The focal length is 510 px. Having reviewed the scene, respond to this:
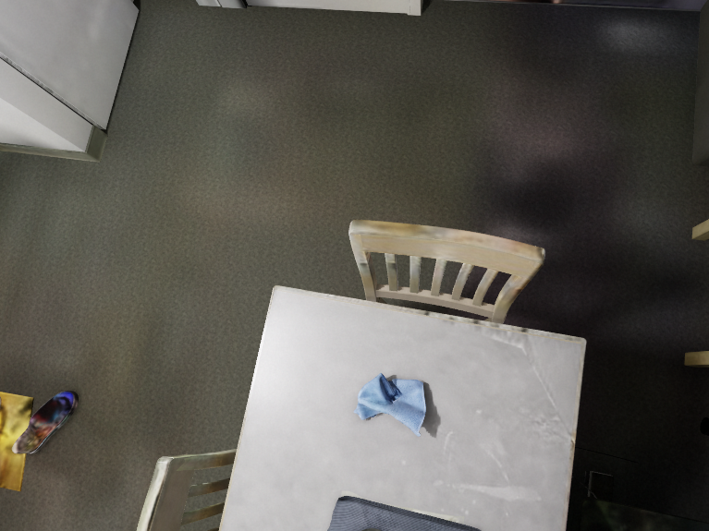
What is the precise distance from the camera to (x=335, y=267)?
81.12 inches

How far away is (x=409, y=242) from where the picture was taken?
1.148 meters

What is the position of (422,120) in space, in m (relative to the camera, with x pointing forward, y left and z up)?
(2.137, -0.289, 0.614)

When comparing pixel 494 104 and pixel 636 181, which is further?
pixel 494 104

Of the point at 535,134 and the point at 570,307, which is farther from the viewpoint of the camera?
the point at 535,134

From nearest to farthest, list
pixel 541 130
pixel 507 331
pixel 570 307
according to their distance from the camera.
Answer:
1. pixel 507 331
2. pixel 570 307
3. pixel 541 130

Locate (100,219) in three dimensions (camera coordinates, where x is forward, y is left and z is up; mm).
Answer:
(2266, 1141, 208)

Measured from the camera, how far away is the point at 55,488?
2.040 metres

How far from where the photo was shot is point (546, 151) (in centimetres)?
203.1

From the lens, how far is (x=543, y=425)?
3.702 ft

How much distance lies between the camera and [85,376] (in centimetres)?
212.1

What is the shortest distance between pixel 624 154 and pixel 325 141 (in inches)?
47.40

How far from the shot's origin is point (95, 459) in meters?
2.041

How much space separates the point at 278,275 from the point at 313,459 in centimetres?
101.7

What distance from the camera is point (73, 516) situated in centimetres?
200.6

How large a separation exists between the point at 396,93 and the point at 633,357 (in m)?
1.404

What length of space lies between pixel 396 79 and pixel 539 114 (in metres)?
0.620
